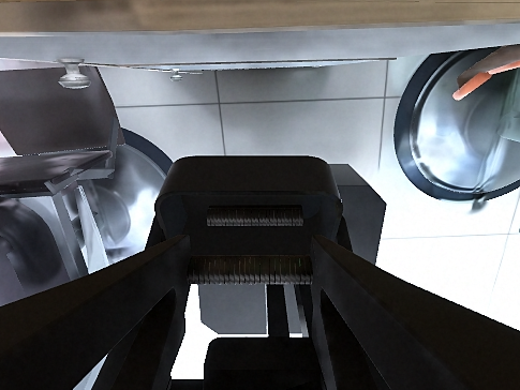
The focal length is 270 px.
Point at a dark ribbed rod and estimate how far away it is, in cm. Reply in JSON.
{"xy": [227, 264], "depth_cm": 7.4}
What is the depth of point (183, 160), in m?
0.088
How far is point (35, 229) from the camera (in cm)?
49.2
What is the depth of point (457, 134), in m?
0.922
